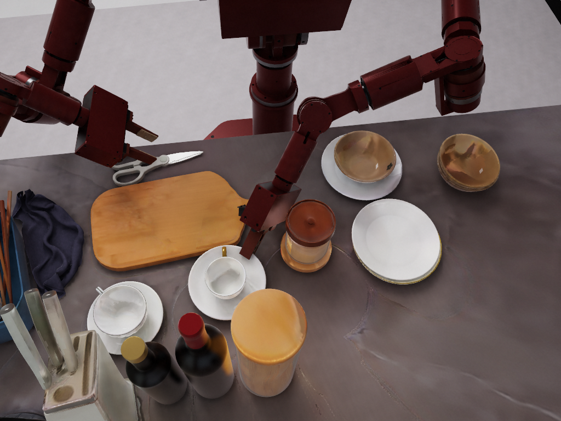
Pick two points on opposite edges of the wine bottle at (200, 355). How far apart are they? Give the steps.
Real size: about 7.1 cm
Endpoints: (177, 361), (228, 349)
Size in pixels = sqrt((228 - 177)^2 + (361 - 349)^2) = 52 px
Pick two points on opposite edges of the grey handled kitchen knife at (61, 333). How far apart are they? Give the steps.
Real size: about 11.6 cm
Endpoints: (47, 291), (74, 370)
Size in pixels = sqrt((74 - 47)^2 + (370 - 291)^2) = 83 px
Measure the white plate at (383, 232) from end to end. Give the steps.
Real size: about 17.7 cm
Endpoints: (363, 207), (427, 271)
Size in pixels = sqrt((427 - 363)^2 + (271 - 207)^2) = 91 px
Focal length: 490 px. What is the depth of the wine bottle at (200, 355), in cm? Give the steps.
Distance = focal length * real size / size in pixels = 490 * 7.1 / 52 = 66.9 cm
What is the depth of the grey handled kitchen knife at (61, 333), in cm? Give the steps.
Distance = focal length * real size / size in pixels = 490 * 11.6 / 83 = 68.5 cm
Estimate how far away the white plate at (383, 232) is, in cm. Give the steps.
Distance = focal length * real size / size in pixels = 490 * 17.7 / 91 = 95.3 cm
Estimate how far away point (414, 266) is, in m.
0.96
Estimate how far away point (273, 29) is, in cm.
113.5
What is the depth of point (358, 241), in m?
0.97
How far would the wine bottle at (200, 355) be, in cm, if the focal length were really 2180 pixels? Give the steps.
Distance = focal length * real size / size in pixels = 2180 * 7.1 / 52 = 297.7 cm
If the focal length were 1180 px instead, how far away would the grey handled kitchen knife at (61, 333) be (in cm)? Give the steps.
Distance = focal length * real size / size in pixels = 1180 * 11.6 / 83 = 164.9 cm
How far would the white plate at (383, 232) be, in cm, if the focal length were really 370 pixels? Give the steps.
Distance = focal length * real size / size in pixels = 370 * 17.7 / 91 = 72.0 cm
